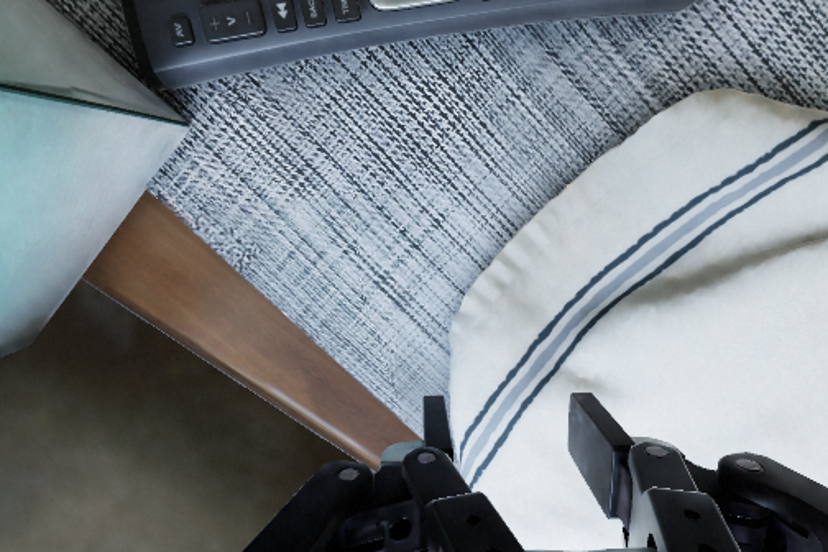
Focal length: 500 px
how much to move the arm left or right and up or down so it lines up with point <363, 457>
I need it in cm. Answer: 5.3 centimeters left and 4.0 centimeters down.
How much more must the gripper move forward for its fingers to be level with point <363, 457> (cm)? Answer: 4.3 centimeters.
